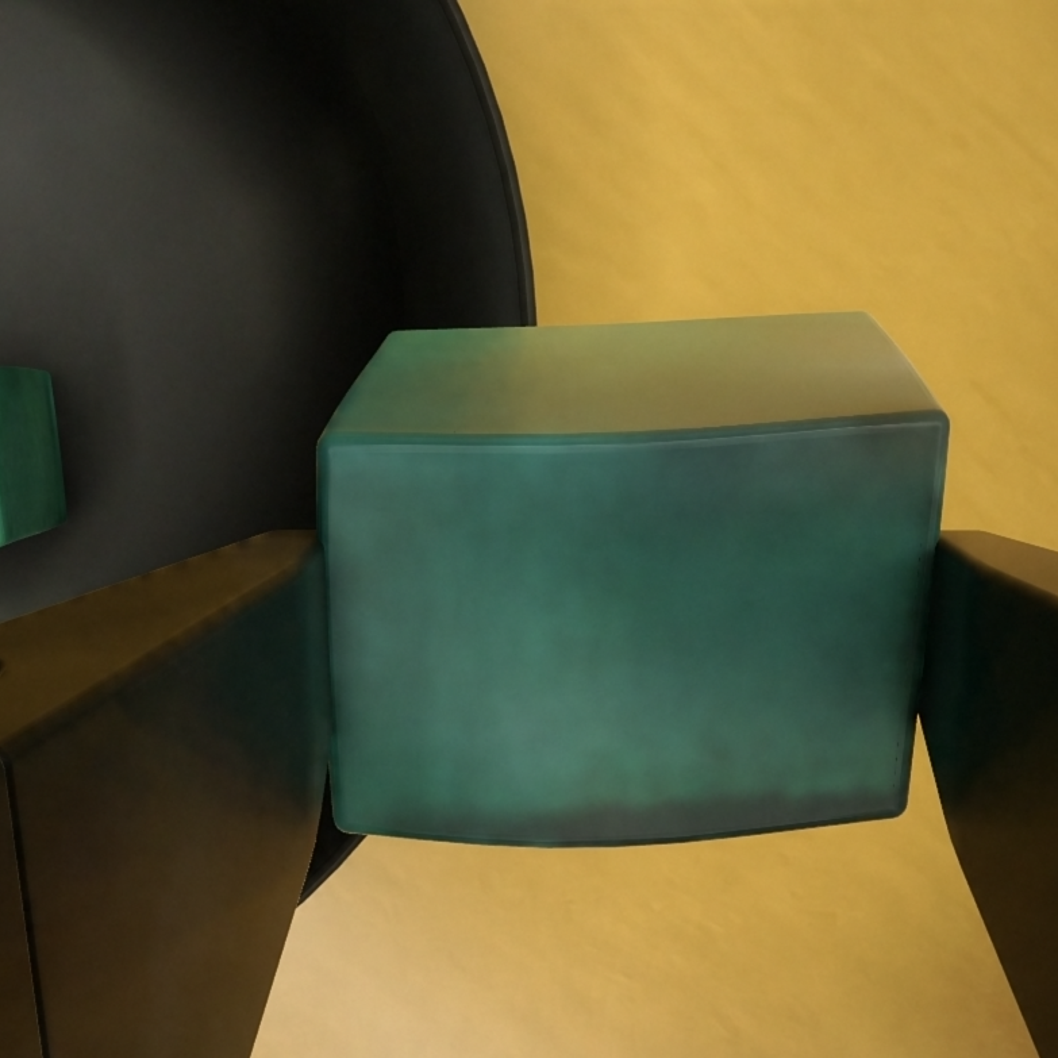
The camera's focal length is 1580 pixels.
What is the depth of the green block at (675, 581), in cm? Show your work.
Actual size ≈ 3.9 cm
Edges: (327, 596), (932, 570)
Size in the image = sqrt((932 - 327)^2 + (596 - 570)^2) = 606 px
Depth = focal length * actual size / size in the image = 1580 * 3.9 / 606 = 10.2 cm
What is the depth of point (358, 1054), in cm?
25.9
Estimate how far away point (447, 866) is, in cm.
25.3
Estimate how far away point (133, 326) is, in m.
0.23
